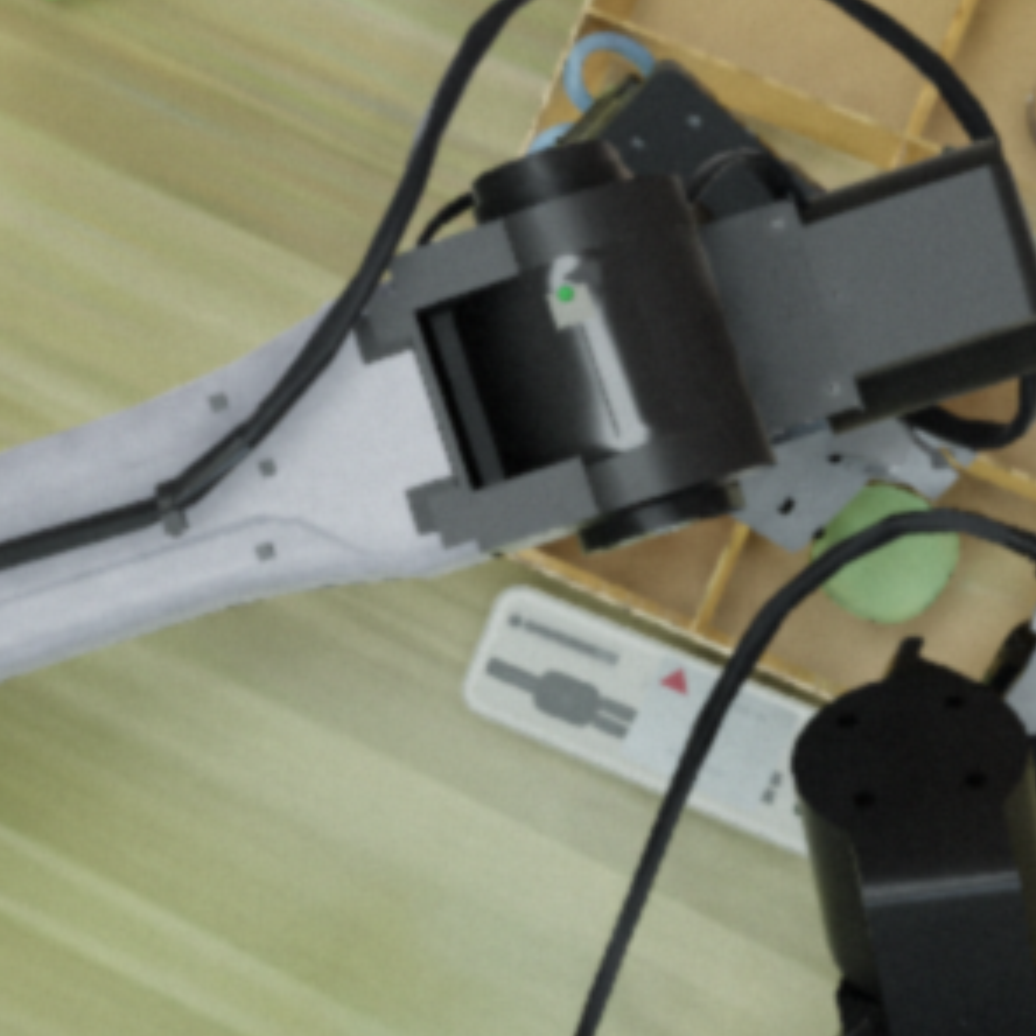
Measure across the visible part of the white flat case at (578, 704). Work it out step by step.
Real size: about 4.6 cm
Opposite edges: (558, 752), (613, 623)
Size in pixels = sqrt((613 - 558)^2 + (752 - 623)^2) = 140 px
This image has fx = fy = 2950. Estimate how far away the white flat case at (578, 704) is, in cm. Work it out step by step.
Depth = focal length * real size / size in pixels = 2950 * 4.6 / 140 = 96.9 cm
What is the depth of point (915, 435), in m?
0.803
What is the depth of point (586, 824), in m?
0.975
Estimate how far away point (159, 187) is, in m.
1.021
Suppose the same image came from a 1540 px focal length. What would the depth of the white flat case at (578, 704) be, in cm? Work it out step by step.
Depth = focal length * real size / size in pixels = 1540 * 4.6 / 140 = 50.6 cm
